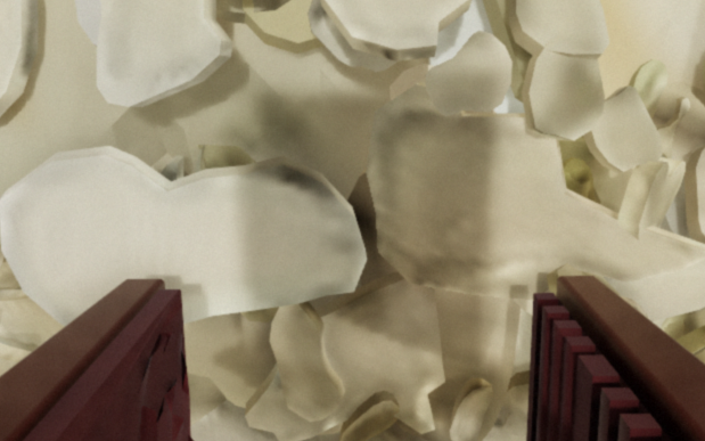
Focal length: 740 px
In camera coordinates, the mushroom slice at pixel (339, 344) has a depth of 96 mm.
Pixel (639, 236) and the mushroom slice at pixel (339, 344) sit about 39 mm from each other.
The picture puts pixel (498, 269) at a depth of 87 mm.
Pixel (677, 92) has a depth from the camera of 95 mm.
The camera is separated from pixel (117, 160) by 79 mm.
